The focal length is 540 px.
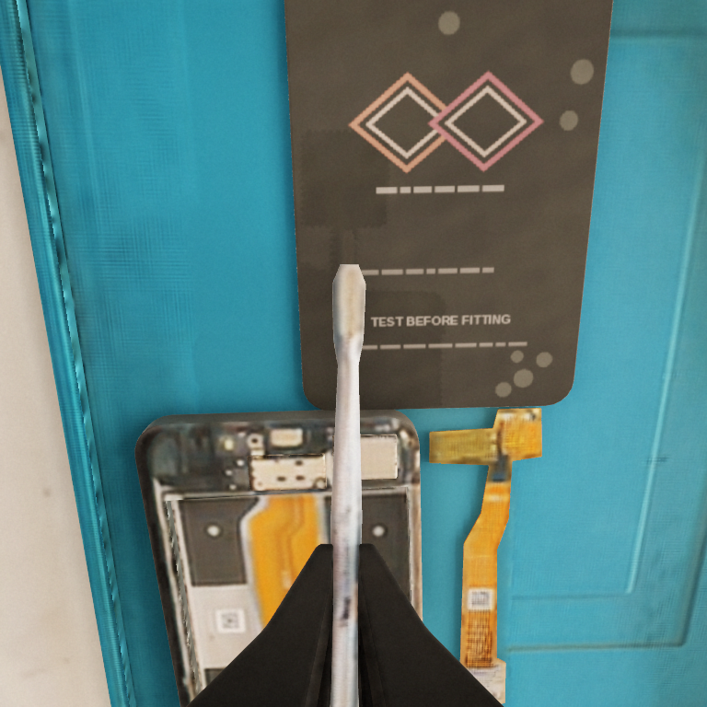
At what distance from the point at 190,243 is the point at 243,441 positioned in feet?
0.168

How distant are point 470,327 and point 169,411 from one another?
3.23 inches

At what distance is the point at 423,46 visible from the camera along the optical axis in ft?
0.389

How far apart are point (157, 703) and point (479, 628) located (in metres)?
0.105

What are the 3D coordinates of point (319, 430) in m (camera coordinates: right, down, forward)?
(-0.009, 0.020, 0.139)

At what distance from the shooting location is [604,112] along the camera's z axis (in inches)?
4.92

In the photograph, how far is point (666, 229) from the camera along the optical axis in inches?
5.23

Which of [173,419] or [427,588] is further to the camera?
[427,588]

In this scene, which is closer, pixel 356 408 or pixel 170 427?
pixel 356 408

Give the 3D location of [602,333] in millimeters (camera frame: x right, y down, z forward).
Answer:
(64, -5, 140)

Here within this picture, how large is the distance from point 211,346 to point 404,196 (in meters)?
0.061

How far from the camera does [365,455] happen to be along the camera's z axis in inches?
5.52

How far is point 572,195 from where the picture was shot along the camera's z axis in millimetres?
128

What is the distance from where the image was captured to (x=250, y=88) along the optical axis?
0.122 meters

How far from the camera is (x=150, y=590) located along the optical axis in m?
0.160

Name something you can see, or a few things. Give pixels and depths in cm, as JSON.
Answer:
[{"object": "orange flex cable", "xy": [515, 428], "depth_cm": 14.5}]

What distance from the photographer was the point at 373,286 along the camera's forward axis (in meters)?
0.133

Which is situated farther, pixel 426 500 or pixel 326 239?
pixel 426 500
